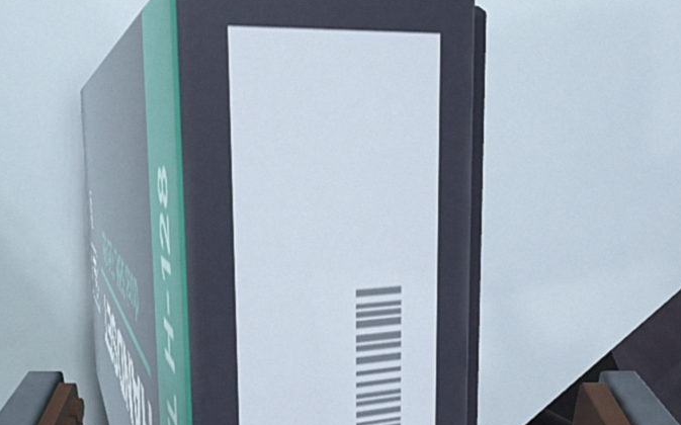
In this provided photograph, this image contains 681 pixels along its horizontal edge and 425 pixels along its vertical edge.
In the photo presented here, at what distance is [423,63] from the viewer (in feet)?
0.303

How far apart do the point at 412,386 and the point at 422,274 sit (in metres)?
0.015

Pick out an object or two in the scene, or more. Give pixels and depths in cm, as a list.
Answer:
- dark box (293, 123): 8.7 cm

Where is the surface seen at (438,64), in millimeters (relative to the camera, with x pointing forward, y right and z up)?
(93, 12, 18)

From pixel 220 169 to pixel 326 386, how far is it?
3.0 centimetres

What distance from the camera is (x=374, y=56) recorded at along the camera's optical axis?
90 mm

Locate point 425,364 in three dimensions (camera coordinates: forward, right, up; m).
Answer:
(0.096, 0.011, -0.020)

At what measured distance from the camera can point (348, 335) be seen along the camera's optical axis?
0.302 feet

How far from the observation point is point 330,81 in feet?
0.289

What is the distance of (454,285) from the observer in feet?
0.318

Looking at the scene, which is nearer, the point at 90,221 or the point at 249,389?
the point at 249,389

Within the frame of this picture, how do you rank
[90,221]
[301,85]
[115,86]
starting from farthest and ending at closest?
[90,221]
[115,86]
[301,85]

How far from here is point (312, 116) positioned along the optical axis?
8.8cm

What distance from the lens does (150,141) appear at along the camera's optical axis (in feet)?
0.336

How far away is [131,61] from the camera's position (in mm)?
118

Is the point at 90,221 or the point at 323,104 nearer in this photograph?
the point at 323,104

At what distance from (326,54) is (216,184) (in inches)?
0.78
